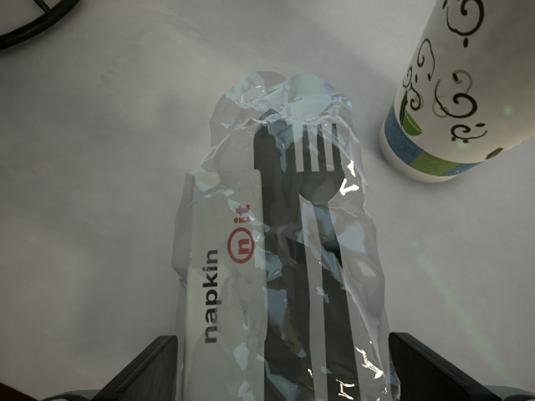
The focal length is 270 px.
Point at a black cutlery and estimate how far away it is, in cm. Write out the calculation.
Position in the image: (254, 193)
Opposite edges: (173, 236), (375, 236)
Apparent size = 375 − 173 = 202 px
Real size ≈ 7.4 cm
Distance = focal length × real size ÷ apparent size = 270 × 7.4 ÷ 202 = 9.9 cm
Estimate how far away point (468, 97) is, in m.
0.107
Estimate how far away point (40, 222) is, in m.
0.159
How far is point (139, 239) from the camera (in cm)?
15.7
